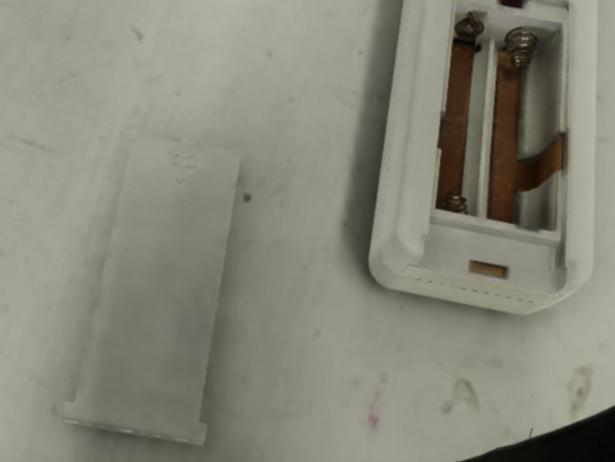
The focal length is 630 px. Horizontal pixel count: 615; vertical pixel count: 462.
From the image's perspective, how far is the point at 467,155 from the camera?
5.38 inches

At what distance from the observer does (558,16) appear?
0.140m

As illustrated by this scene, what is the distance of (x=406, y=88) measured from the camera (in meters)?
0.131

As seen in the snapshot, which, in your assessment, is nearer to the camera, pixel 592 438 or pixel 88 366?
pixel 592 438

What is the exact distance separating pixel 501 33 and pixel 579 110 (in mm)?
26

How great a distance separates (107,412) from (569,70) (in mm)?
110

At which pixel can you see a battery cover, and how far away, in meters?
(131,315), 0.120 meters

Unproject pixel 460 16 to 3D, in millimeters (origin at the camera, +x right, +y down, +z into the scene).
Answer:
(31, -44, 141)

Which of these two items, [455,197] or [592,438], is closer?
[592,438]

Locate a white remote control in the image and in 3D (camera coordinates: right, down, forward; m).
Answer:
(511,36), at (0.041, -0.040, 0.143)

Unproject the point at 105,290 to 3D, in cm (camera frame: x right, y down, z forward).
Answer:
(-4.0, 1.2, 12.1)

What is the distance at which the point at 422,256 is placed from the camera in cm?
11.8

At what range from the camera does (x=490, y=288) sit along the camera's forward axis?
0.396ft

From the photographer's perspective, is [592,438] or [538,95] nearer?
[592,438]

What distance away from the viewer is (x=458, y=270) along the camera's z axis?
0.386ft

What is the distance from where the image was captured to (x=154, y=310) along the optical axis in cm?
12.2

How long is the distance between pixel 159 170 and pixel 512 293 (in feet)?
0.240

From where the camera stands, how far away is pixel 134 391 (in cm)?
11.5

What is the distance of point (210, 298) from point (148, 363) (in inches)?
0.70
